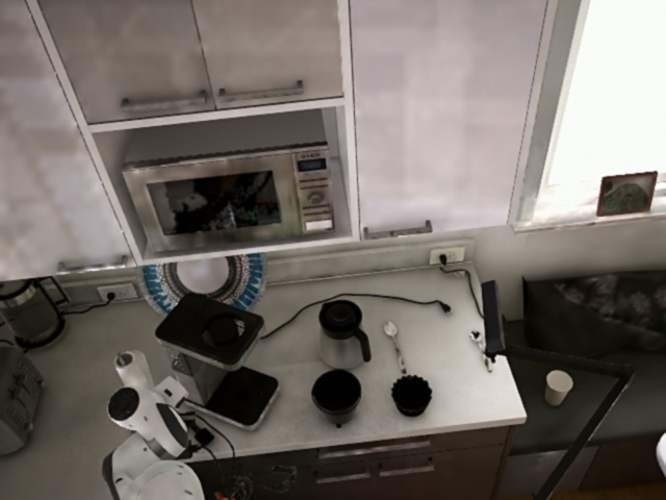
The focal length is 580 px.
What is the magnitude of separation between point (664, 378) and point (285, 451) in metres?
1.445

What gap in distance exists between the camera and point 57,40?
1.108m

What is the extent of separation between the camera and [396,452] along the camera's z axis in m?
1.809

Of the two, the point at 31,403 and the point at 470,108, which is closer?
the point at 470,108

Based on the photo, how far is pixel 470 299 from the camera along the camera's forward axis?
2.012m

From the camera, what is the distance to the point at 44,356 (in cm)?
195.9

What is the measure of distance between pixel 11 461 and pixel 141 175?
3.238ft

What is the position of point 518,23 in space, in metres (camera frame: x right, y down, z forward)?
(0.371, -0.452, 1.167)

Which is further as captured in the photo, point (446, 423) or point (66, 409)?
point (66, 409)

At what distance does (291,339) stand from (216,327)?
0.434 meters

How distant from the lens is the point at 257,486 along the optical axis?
1881 mm

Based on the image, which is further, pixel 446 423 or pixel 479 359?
pixel 479 359

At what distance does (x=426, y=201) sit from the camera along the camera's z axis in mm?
1460

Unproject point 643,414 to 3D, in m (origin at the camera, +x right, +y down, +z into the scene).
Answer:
(1.107, 0.584, 2.080)

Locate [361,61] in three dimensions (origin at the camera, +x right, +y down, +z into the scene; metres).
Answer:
(0.058, -0.384, 1.193)

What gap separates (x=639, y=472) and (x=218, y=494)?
2070 millimetres

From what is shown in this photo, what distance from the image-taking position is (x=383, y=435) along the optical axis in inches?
66.26

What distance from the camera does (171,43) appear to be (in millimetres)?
1132

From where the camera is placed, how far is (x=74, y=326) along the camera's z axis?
2.046 m

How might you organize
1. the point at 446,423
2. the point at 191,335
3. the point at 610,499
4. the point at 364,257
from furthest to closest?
the point at 610,499 → the point at 364,257 → the point at 446,423 → the point at 191,335

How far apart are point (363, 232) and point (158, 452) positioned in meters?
0.710

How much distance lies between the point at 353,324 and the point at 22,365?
1002mm

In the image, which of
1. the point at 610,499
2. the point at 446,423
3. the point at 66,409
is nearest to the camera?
the point at 446,423
